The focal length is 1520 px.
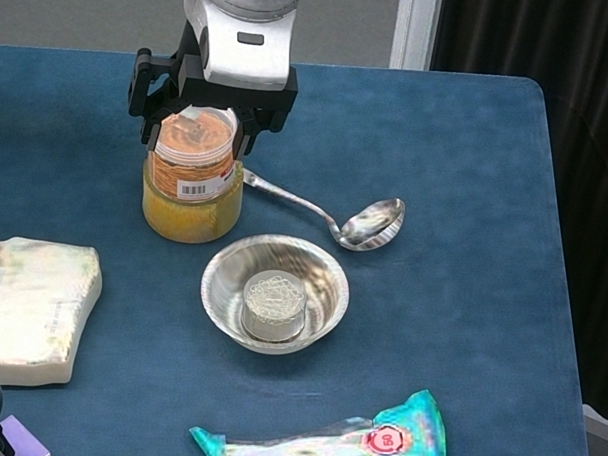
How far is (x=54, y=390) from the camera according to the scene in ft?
4.411

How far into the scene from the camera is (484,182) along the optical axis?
1550 millimetres

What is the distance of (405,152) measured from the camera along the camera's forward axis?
1.571 metres

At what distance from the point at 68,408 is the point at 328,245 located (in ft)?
1.006

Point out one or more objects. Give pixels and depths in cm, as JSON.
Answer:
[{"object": "small round clear container", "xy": [276, 303], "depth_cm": 137.4}, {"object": "silver ladle", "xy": [385, 222], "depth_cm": 148.7}, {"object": "jar", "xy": [218, 177], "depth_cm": 141.6}]

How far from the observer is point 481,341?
4.641ft

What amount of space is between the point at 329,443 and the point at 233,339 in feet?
0.493

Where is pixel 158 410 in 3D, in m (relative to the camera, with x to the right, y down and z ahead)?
(-0.128, 0.161, 1.338)

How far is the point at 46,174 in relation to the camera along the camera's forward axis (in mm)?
1515

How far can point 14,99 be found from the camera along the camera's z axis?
158.2 cm

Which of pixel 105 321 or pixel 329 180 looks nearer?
pixel 105 321

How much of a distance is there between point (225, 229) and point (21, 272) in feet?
0.679

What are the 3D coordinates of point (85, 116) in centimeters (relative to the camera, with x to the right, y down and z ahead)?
(-22.6, -11.6, 157.4)

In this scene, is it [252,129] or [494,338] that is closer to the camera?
[252,129]

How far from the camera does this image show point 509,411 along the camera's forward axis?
1.364 meters

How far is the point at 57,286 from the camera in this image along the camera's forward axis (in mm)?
1372

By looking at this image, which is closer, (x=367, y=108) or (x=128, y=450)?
(x=128, y=450)

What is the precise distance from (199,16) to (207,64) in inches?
1.73
